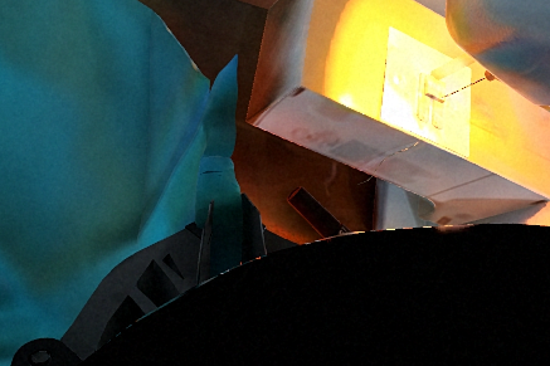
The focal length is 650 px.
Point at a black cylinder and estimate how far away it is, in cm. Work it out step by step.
Location: (320, 221)
Edge pixels: (293, 191), (334, 232)
Size in the image = sqrt((334 - 293)**2 + (232 - 191)**2) = 58 px
Real size ~ 3.4 cm
Distance from the camera = focal length * real size / size in the image = 650 * 3.4 / 58 = 38.1 cm
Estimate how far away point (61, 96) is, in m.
0.30
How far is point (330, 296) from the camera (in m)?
0.02
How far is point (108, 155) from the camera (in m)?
0.28
